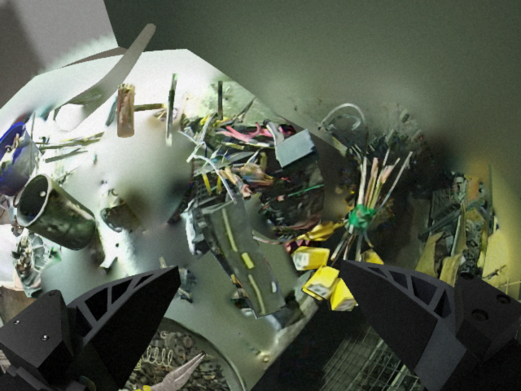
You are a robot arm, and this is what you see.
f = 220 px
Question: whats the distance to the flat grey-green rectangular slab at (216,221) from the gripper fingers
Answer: Distance is 140 millimeters.

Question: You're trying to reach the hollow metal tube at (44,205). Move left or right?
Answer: I'm going with left.

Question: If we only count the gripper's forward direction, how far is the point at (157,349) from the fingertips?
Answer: About 95 millimeters.

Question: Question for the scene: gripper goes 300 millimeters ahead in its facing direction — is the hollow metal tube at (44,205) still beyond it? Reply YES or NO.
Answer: NO.

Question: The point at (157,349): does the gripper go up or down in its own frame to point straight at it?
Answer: To aim directly at the point at (157,349), the end effector must shift, in its own frame, down.

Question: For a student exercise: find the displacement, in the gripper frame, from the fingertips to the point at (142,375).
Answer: To get to the point at (142,375): 160 millimeters left, 213 millimeters down and 71 millimeters forward.

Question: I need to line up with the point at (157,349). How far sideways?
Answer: That's 134 millimeters left.

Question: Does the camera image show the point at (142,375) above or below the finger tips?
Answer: The point at (142,375) appears below the finger tips in the camera image.

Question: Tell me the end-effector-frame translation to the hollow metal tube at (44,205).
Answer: Using the gripper's own axes, the move from the fingertips to the hollow metal tube at (44,205) is 296 millimeters left, 18 millimeters up and 112 millimeters forward.

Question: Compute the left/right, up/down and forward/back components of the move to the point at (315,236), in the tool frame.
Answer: The hand-frame displacement from the fingertips to the point at (315,236) is 80 millimeters right, 35 millimeters down and 169 millimeters forward.

